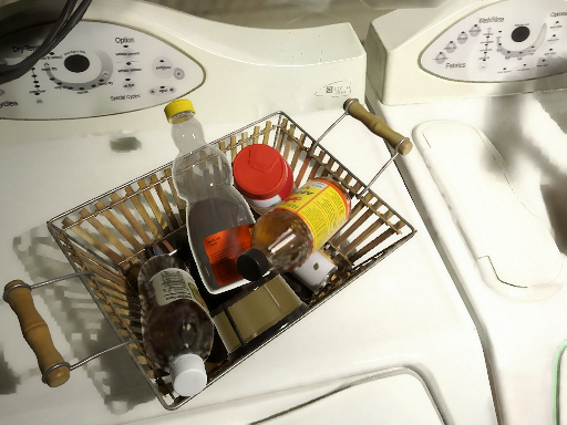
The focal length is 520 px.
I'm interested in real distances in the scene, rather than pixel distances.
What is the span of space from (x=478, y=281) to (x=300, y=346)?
25.3 centimetres

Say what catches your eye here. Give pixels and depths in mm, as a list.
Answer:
- clear bottle (219, 206): 579 mm
- dark brown bottle (183, 323): 473 mm
- translucent cylinder (238, 335): 485 mm
- washing machine lid (477, 166): 781 mm
- slatted basket (352, 106): 647 mm

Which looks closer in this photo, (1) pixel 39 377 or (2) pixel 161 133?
(1) pixel 39 377

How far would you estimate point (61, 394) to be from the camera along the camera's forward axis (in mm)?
543

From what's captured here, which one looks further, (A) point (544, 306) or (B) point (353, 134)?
(B) point (353, 134)

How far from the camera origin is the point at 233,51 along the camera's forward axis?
79.1cm

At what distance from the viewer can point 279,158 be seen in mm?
586

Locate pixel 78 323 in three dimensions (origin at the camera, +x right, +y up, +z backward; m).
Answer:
(-0.236, -0.128, -0.595)

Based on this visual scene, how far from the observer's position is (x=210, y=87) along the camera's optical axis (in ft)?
2.60

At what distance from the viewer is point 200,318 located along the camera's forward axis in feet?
1.60

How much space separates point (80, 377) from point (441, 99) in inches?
27.44

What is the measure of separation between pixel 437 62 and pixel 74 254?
2.085ft

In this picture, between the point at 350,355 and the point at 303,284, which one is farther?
the point at 303,284

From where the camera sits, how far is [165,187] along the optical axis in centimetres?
73.1

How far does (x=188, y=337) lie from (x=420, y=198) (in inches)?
16.85

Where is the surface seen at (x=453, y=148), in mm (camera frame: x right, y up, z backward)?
(263, 99, -802)

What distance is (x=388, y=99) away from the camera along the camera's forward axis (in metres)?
0.87

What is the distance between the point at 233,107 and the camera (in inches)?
32.11
